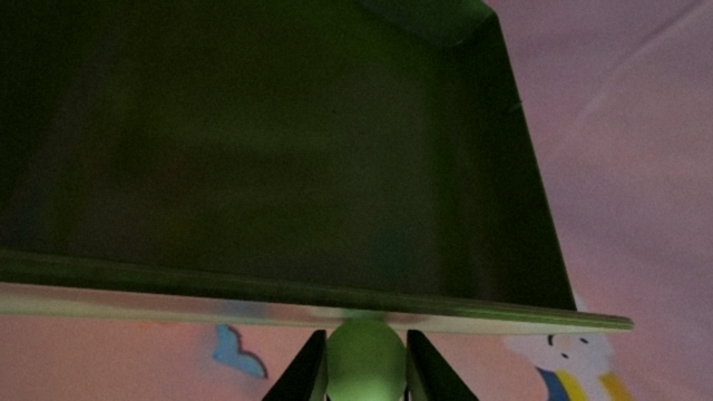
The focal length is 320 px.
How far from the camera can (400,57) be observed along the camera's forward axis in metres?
0.203

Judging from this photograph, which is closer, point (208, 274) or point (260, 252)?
point (208, 274)

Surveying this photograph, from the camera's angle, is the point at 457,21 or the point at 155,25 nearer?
the point at 155,25

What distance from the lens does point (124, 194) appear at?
0.325 ft

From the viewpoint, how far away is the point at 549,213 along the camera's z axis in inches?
5.92

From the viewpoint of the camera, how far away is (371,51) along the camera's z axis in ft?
0.624

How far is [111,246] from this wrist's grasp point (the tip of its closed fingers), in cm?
7.9

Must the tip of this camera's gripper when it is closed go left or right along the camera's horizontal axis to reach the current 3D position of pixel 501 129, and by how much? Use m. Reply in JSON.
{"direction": "right", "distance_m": 0.082}

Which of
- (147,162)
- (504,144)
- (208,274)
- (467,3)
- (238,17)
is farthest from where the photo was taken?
(467,3)

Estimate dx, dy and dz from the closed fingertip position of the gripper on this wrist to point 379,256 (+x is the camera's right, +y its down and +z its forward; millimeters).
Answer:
(8, -18, 48)

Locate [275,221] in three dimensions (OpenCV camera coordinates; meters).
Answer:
(-0.031, 0.008, 0.121)

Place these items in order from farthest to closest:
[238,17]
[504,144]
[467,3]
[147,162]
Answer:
1. [467,3]
2. [504,144]
3. [238,17]
4. [147,162]

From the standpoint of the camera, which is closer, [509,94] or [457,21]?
[509,94]

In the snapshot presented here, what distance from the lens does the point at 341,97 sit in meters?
0.163

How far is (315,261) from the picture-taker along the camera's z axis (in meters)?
0.123

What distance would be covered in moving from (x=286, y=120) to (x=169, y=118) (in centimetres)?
4.5

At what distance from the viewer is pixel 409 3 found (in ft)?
0.667

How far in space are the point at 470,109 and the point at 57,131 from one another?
0.658ft

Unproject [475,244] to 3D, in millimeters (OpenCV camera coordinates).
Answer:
(63, 24, 170)

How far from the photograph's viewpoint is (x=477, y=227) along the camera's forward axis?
0.572ft

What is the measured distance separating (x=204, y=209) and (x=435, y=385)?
0.291 ft

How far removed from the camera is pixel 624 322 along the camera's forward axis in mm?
101

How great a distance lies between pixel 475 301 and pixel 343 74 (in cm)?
13.8

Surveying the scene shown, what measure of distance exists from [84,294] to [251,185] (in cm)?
7.4

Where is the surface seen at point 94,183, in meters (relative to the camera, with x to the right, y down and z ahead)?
(-0.079, -0.005, 0.096)

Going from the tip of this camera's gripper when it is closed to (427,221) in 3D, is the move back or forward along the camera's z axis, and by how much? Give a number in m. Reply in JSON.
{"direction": "forward", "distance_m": 0.070}

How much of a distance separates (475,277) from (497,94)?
111 millimetres
